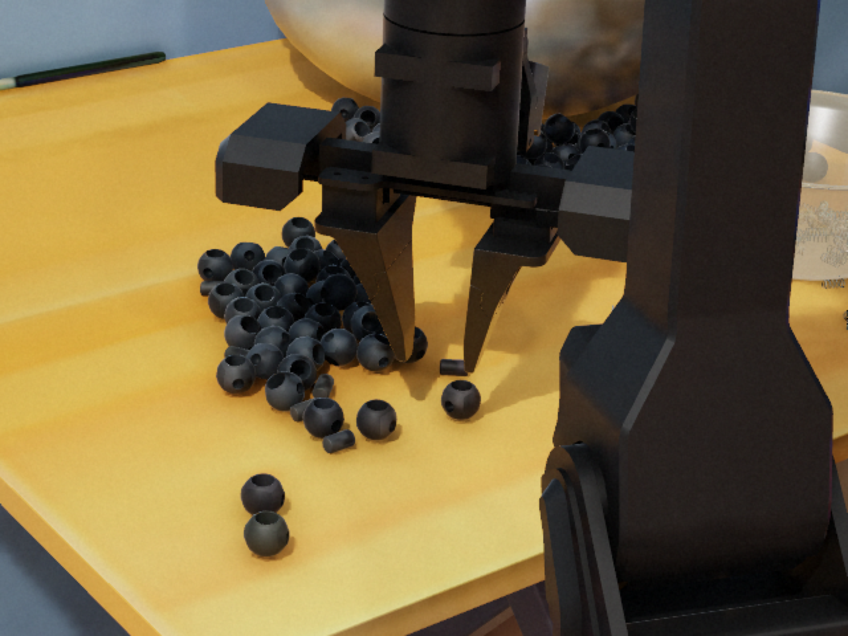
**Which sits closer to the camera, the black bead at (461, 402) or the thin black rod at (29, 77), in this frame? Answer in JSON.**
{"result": "black bead"}

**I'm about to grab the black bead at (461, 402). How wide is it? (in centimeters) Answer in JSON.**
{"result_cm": 1.7}

